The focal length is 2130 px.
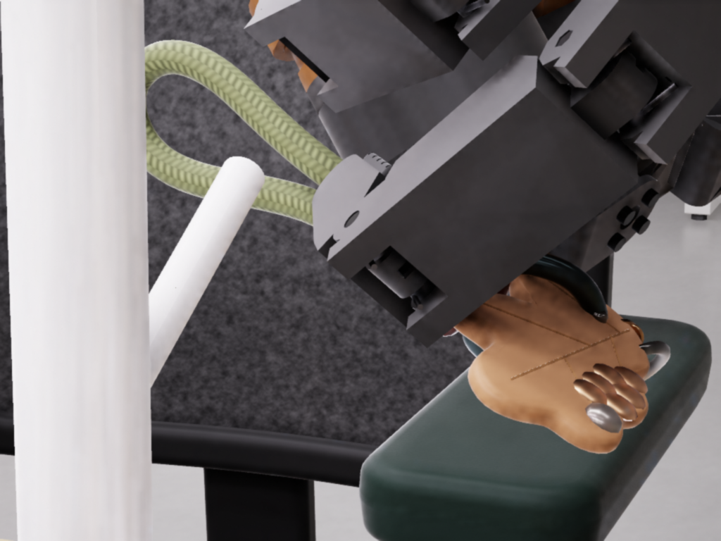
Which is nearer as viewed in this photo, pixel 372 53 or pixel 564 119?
pixel 564 119

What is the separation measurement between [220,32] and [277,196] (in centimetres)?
87.1

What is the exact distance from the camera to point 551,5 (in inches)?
34.61

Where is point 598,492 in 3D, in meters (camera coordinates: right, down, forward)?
(0.078, 0.073, 0.699)

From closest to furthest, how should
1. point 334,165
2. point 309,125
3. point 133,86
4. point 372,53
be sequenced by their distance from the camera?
point 133,86, point 372,53, point 334,165, point 309,125

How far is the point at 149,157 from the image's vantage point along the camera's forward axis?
0.46 meters

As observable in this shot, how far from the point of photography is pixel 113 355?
29.9 centimetres

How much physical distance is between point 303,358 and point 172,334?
97.6cm

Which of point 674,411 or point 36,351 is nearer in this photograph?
point 36,351

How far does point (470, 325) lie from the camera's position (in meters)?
0.39

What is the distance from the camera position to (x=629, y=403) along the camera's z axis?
0.39 m

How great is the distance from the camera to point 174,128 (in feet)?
4.27

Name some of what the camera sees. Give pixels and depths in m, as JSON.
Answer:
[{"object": "keychain", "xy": [567, 339], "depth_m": 0.398}, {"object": "white stand", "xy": [79, 258], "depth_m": 0.294}]

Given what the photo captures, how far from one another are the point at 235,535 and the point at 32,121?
107.9 centimetres

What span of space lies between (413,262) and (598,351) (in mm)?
48

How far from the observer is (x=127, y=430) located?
303mm

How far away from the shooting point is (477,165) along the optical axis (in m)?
0.36

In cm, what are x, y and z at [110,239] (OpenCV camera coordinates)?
(-3.5, -0.4, 29.5)
